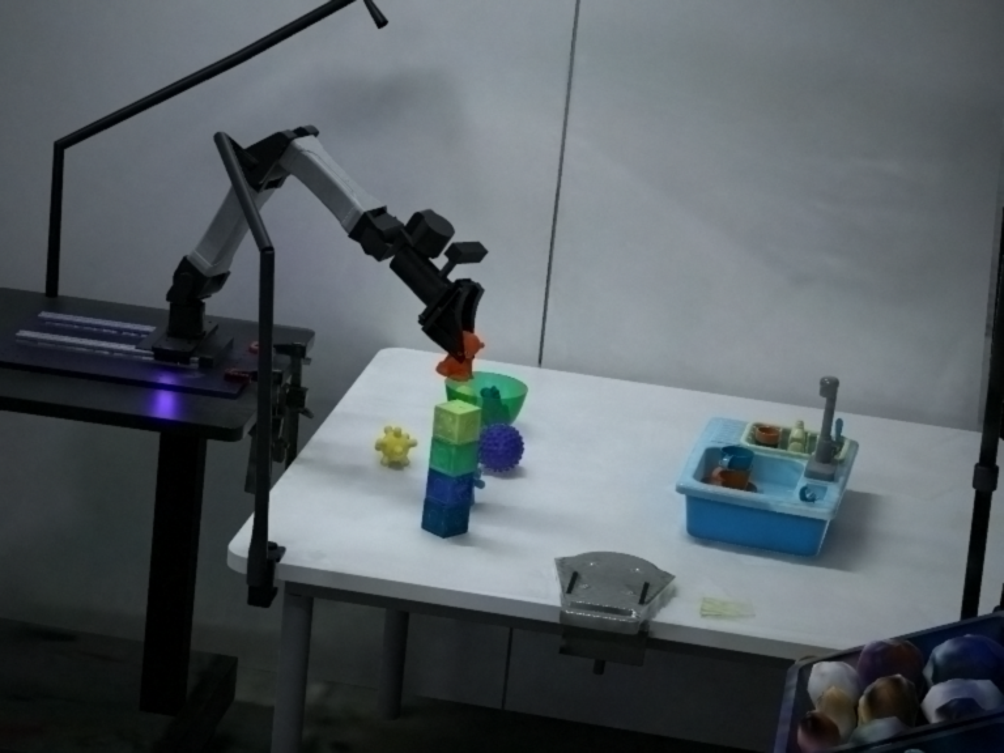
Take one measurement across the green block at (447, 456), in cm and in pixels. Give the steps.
Physical span: about 7.5 cm
Opposite edges: (430, 455), (476, 459)
Apparent span = sqrt((476 - 430)^2 + (459 - 455)^2) = 46 px
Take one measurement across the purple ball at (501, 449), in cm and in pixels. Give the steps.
Physical span: about 8.3 cm
Opposite edges: (501, 423), (501, 471)
Apparent span = 471 - 423 = 48 px
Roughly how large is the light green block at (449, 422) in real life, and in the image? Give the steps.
Physical span: about 7.6 cm
Opposite edges: (433, 422), (480, 422)
Apparent span = 480 - 433 = 47 px
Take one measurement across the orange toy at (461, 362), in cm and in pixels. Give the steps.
Physical span: about 7.9 cm
Opposite edges: (450, 378), (479, 340)
Apparent span = sqrt((479 - 450)^2 + (378 - 340)^2) = 48 px
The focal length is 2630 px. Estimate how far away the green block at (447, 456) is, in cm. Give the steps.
Depth = focal length * physical span / apparent span = 2630 * 7.5 / 46 = 428.8 cm
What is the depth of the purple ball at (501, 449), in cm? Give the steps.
Depth = focal length * physical span / apparent span = 2630 * 8.3 / 48 = 454.8 cm
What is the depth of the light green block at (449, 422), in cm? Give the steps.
Depth = focal length * physical span / apparent span = 2630 * 7.6 / 47 = 425.3 cm
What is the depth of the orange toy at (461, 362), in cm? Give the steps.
Depth = focal length * physical span / apparent span = 2630 * 7.9 / 48 = 432.9 cm
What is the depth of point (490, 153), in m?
5.07
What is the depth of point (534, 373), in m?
5.14
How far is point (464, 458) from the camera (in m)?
4.21
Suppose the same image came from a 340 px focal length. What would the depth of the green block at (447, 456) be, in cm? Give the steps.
Depth = focal length * physical span / apparent span = 340 * 7.5 / 46 = 55.4 cm
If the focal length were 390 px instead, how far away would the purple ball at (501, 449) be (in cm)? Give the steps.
Depth = focal length * physical span / apparent span = 390 * 8.3 / 48 = 67.4 cm
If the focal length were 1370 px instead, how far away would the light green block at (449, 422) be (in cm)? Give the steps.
Depth = focal length * physical span / apparent span = 1370 * 7.6 / 47 = 221.5 cm
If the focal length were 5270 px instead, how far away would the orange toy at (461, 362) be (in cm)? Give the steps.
Depth = focal length * physical span / apparent span = 5270 * 7.9 / 48 = 867.4 cm
